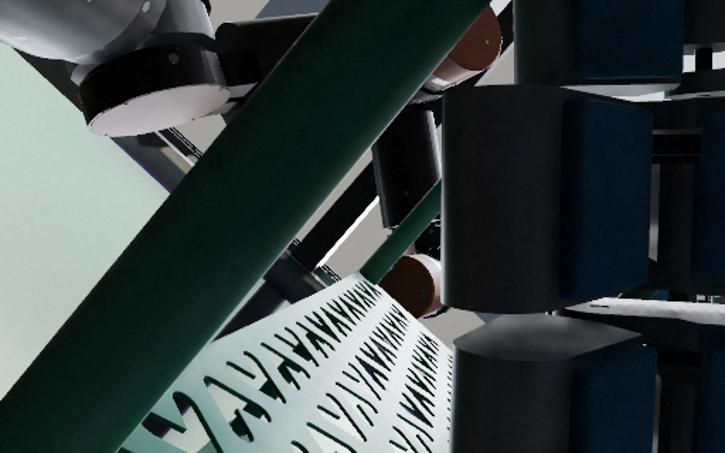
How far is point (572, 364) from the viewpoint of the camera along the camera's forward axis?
73 millimetres

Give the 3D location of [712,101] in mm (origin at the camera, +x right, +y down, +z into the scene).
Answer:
(46, -16, 88)

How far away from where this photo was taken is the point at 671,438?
0.094 metres

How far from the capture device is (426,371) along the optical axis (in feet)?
1.508

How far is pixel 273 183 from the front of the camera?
3.89 inches

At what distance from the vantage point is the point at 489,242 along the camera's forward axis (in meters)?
0.071

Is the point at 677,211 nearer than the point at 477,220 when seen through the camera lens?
No

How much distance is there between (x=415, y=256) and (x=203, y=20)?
12.31 inches

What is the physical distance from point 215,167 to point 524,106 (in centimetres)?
4.9

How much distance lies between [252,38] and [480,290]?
0.530 metres

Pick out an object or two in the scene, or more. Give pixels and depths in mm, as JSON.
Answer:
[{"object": "green tube", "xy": [237, 220], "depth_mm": 98}]

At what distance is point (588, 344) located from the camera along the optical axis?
0.079m

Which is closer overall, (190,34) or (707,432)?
(707,432)

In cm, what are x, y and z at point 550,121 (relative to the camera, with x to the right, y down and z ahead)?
(2.0, -1.1, 7.1)

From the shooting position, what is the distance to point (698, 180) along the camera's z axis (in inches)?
3.50

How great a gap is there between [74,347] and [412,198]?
2.086ft

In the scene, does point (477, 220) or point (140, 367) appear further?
point (140, 367)

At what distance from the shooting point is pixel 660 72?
11.2 cm
